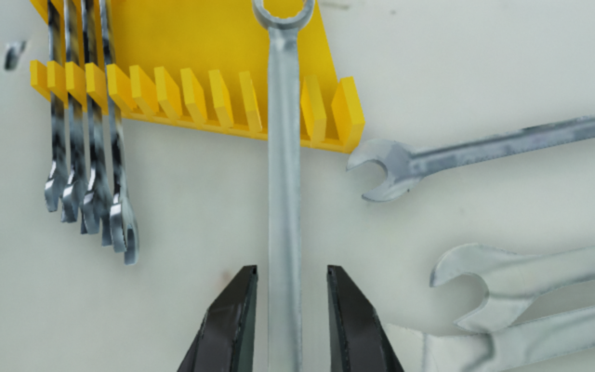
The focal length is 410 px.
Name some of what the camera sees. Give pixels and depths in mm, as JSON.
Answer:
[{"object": "silver wrench", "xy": [287, 54], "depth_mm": 116}]

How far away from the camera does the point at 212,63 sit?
0.148 meters

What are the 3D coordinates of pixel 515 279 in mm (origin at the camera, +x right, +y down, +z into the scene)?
(65, 28, 123)

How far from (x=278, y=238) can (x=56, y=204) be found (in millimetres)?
67

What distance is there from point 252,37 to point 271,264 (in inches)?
3.35

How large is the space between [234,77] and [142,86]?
32 millimetres

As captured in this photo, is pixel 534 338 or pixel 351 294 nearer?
pixel 351 294

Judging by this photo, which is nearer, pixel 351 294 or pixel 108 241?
pixel 351 294

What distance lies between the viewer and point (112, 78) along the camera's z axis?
0.420 ft

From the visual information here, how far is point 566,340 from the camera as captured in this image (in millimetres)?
118

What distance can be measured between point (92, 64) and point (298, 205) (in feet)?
0.261

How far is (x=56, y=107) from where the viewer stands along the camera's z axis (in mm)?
133

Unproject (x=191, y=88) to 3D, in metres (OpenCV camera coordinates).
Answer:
(-0.032, -0.029, 0.125)

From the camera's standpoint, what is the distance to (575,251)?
0.412 ft

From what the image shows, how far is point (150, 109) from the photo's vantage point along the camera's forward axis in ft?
0.439

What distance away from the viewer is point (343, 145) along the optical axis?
0.135 m

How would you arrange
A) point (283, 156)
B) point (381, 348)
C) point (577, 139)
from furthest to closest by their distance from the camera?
point (577, 139) → point (283, 156) → point (381, 348)

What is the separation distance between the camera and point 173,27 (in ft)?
0.499
